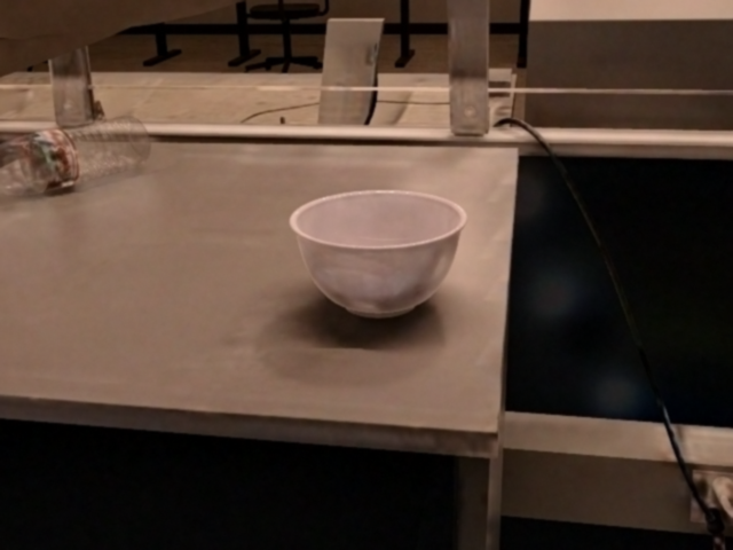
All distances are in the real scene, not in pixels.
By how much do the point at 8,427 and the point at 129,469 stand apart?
0.511 feet

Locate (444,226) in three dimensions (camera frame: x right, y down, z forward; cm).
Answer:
(5.9, -3.7, 66.8)

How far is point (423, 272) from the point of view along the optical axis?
1.982ft

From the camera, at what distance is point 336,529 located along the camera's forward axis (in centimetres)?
81.3

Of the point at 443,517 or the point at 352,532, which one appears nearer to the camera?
the point at 443,517

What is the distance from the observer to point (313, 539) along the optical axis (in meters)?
0.802

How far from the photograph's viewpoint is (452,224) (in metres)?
0.656

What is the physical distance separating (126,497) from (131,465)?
0.179 feet

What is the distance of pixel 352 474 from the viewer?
0.890 meters

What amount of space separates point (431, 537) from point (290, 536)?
0.198 metres

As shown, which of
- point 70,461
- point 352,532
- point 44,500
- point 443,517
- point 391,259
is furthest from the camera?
point 70,461

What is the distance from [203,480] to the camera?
888 millimetres

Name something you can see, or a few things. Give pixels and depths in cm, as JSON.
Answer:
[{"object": "white bowl", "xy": [370, 251], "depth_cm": 58.4}, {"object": "clear plastic bottle", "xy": [21, 164], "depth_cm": 90.5}]

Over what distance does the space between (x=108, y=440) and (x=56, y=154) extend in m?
0.307

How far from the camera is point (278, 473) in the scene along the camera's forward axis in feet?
2.937

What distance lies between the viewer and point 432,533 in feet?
2.155

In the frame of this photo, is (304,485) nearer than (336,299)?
No

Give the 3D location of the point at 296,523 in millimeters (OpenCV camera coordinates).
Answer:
(-65, 230, 823)
